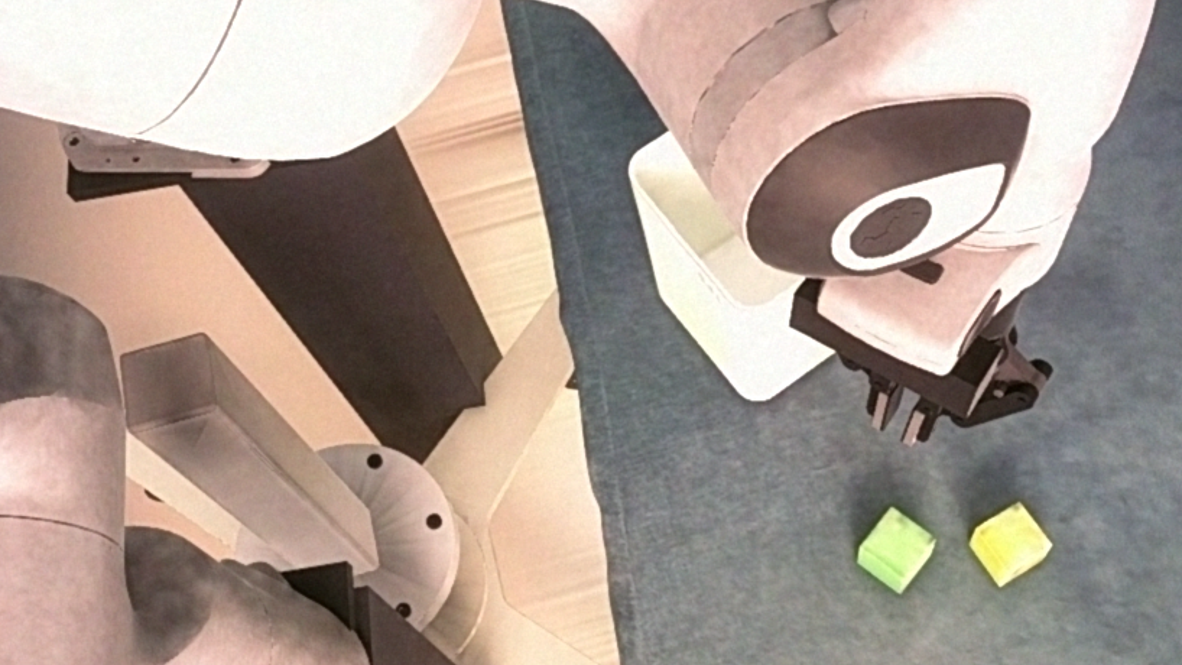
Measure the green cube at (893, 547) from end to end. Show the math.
True size ≈ 4.0 cm
Endpoints: (871, 531), (920, 567)
Apparent size = √((920 - 871)² + (567 - 531)²) = 61 px
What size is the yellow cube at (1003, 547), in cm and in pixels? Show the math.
True size ≈ 4.5 cm
Endpoints: (982, 563), (1036, 524)
Apparent size = √((1036 - 982)² + (563 - 524)²) = 67 px
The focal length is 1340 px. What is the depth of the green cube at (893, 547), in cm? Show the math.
Distance from the camera = focal length · true size / apparent size = 1340 · 4.0 / 61 = 87.9 cm
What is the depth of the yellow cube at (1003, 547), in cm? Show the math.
Distance from the camera = focal length · true size / apparent size = 1340 · 4.5 / 67 = 90.0 cm
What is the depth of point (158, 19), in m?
0.281
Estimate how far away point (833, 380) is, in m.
0.936
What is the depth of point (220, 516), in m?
1.511
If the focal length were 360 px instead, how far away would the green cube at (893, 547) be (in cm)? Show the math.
Distance from the camera = focal length · true size / apparent size = 360 · 4.0 / 61 = 23.6 cm
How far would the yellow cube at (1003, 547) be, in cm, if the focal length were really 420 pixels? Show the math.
Distance from the camera = focal length · true size / apparent size = 420 · 4.5 / 67 = 28.2 cm
